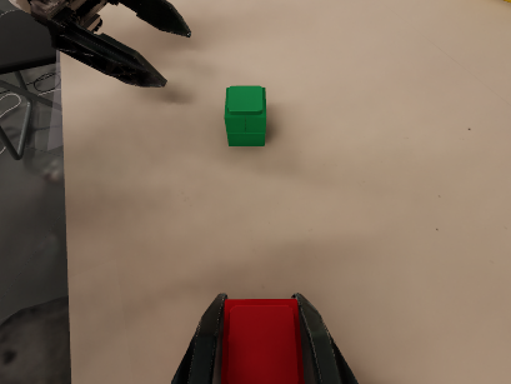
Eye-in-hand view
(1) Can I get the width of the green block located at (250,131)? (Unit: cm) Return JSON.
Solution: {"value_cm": 3.2}
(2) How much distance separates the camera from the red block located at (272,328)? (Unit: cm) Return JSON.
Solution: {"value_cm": 10.3}
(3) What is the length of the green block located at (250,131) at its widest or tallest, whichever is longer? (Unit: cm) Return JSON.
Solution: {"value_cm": 5.1}
